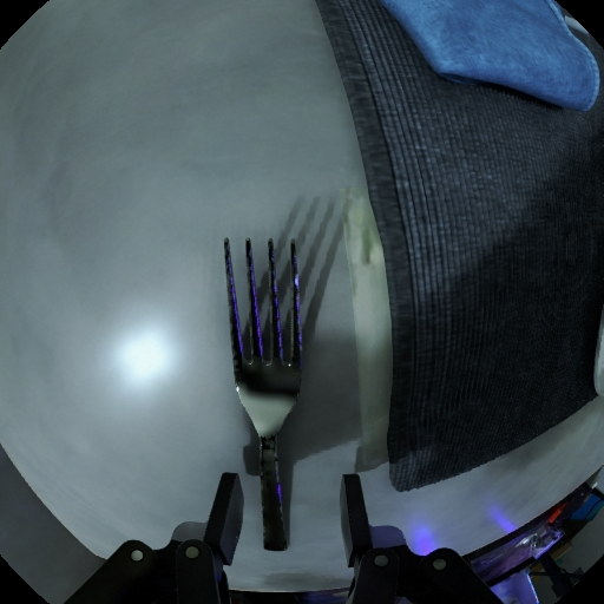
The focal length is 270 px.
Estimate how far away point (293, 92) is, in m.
0.073
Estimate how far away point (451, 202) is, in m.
0.081
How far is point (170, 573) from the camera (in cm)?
4.7
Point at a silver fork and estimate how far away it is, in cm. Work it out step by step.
Pixel: (267, 381)
Opposite edges: (238, 395), (299, 391)
Size in pixels = √((299 − 238)² + (395 − 391)²) = 61 px
Physical size ≈ 2.3 cm
Depth = focal length × physical size ÷ size in pixels = 270 × 2.3 ÷ 61 = 10.2 cm
